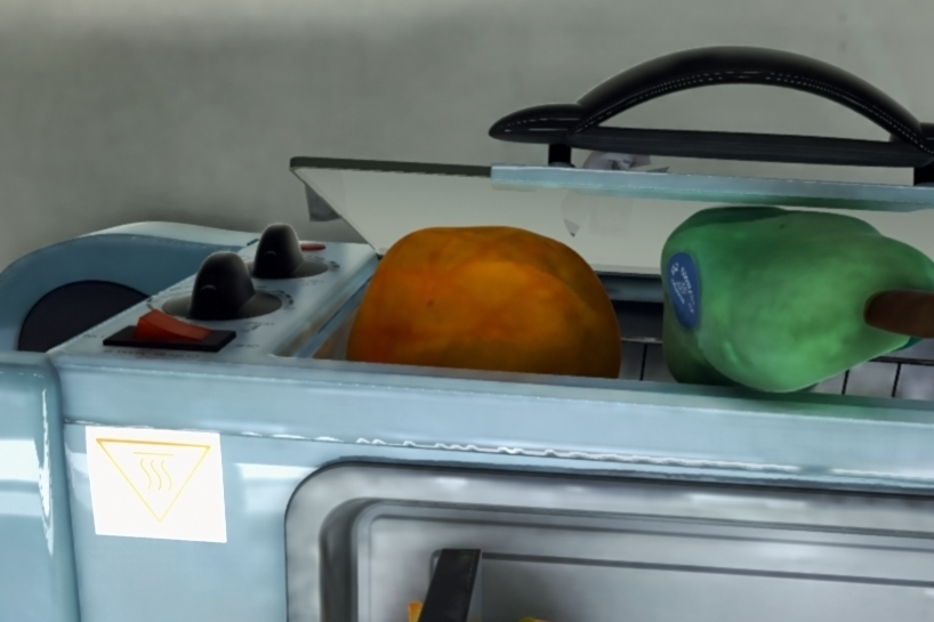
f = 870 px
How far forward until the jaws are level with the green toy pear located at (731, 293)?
Approx. 0.055 meters.
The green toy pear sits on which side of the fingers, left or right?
Right.
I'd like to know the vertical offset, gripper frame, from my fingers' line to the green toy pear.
Up: 0.047 meters.
